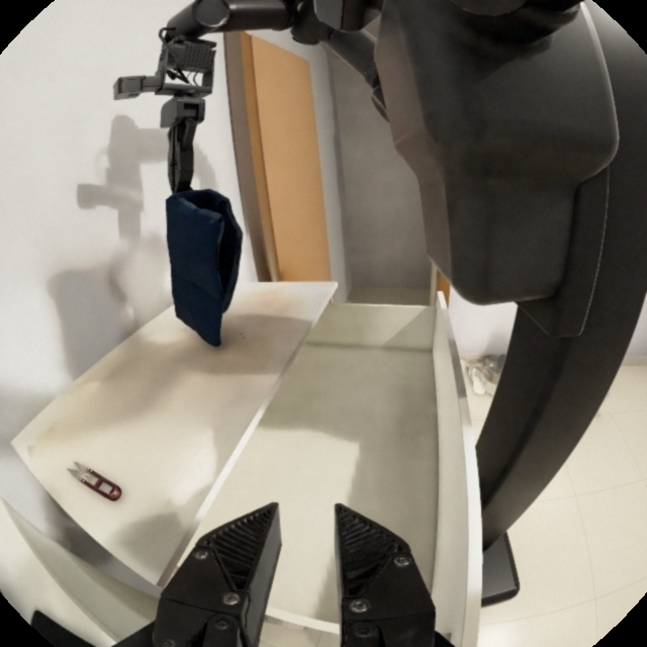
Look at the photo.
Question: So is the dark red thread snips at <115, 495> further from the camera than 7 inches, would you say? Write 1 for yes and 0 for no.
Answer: 1

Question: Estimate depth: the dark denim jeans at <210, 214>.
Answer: 14.9 inches

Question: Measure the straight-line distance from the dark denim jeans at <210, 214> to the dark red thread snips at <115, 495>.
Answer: 15.3 inches

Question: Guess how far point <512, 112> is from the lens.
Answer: 5.5 inches

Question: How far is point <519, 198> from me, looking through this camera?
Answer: 8.0 inches

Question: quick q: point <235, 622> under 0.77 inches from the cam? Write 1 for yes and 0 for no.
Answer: 0

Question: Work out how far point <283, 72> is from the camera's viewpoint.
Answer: 43.8 inches

